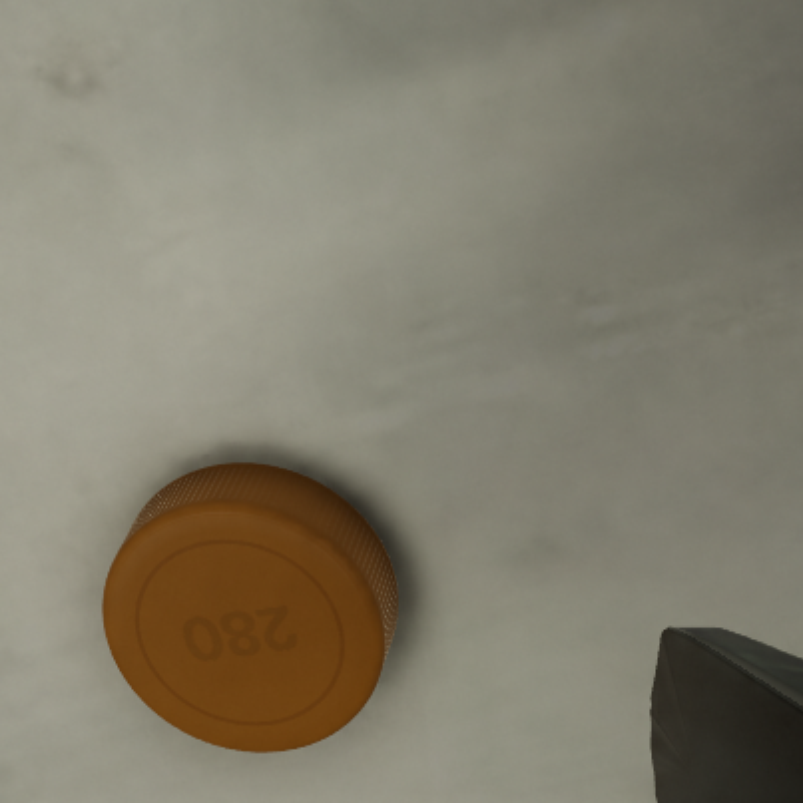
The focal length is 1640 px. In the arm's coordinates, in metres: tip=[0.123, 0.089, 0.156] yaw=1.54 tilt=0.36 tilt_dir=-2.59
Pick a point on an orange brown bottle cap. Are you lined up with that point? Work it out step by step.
Orange brown bottle cap: pixel (256, 650)
Spot straight below the gripper: (415, 257)
Error right in the image ≈ -0.018 m
Error up in the image ≈ -0.054 m
Image right, in the arm's axes = (cos(yaw), sin(yaw)) = (cos(1.54), sin(1.54)) = (0.031, 1.000)
Image up, in the arm's axes = (-sin(yaw), cos(yaw)) = (-1.000, 0.031)
Move = error right × image right + error up × image up = -0.018 × (0.031, 1.000) + (-0.054) × (-1.000, 0.031) = (0.053, -0.020) m
New position = tip + move = (0.123, 0.089) + (0.053, -0.020) = (0.176, 0.069) m
Distance to move = √(0.053² + (-0.020)²) = 0.057 m
Lined up (within 0.02 m)? 0.057 ≥ 0.02, so no
